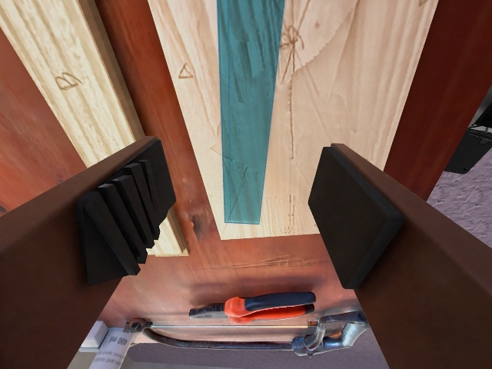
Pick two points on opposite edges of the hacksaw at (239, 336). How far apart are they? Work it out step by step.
True size ≈ 41.0 cm
Opposite edges: (152, 339), (364, 332)
Size in pixels = √((364 - 152)² + (339 - 332)²) = 212 px
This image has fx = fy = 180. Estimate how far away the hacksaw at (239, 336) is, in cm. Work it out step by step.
Distance from the camera = focal length · true size / size in pixels = 180 · 41.0 / 212 = 34.8 cm
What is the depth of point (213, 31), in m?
0.096
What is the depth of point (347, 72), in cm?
10.4
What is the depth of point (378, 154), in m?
0.131
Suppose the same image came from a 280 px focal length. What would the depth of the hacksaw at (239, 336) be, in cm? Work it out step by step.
Distance from the camera = focal length · true size / size in pixels = 280 · 41.0 / 212 = 54.2 cm
